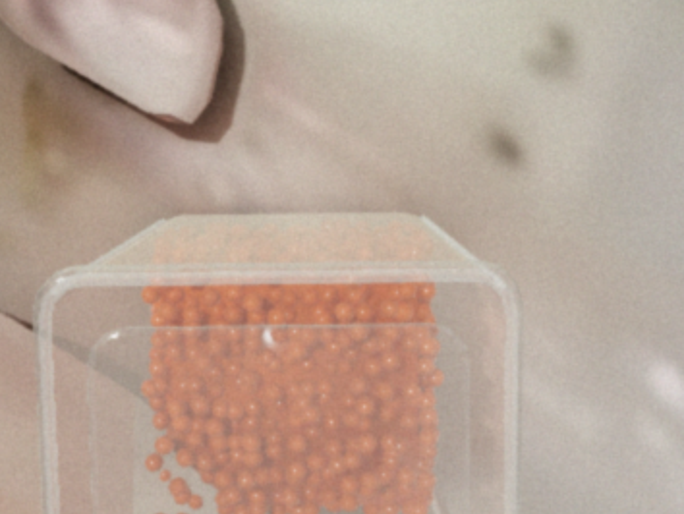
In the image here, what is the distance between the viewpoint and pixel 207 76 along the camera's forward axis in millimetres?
170

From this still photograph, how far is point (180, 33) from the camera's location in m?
0.166

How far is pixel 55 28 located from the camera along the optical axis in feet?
0.539

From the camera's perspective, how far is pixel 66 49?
16.5 centimetres

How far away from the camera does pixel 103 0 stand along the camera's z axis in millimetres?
163

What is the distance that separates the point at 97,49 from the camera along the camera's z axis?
165 mm
